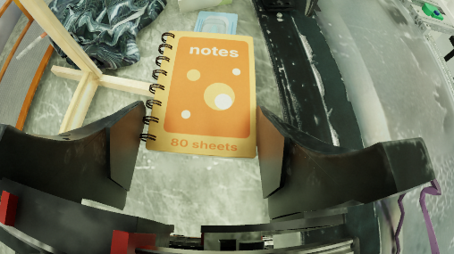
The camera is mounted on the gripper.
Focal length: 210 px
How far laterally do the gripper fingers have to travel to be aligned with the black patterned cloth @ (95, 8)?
223 millimeters left to line up with the black patterned cloth @ (95, 8).

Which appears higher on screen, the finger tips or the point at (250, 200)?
The finger tips are higher in the image.

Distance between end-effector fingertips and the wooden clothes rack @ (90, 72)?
It measures 231 millimeters.

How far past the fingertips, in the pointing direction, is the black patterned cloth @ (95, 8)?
Around 264 millimeters to go.

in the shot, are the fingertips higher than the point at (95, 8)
No.

